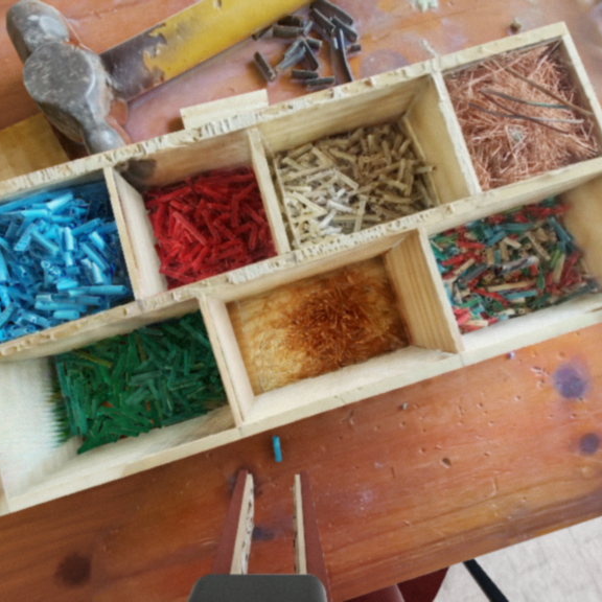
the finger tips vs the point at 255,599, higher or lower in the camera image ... higher
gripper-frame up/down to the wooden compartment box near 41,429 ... up by 0.017 metres
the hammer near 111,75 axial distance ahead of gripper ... 0.087 metres
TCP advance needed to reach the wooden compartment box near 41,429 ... 0.022 metres
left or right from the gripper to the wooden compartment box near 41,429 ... left
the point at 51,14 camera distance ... 0.173 metres
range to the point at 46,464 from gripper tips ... 0.114 metres
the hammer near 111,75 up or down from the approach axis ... up
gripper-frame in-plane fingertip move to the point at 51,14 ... left by 0.138 metres, up by 0.248 metres
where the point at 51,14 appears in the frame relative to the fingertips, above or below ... above
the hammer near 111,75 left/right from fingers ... left by 0.101 metres
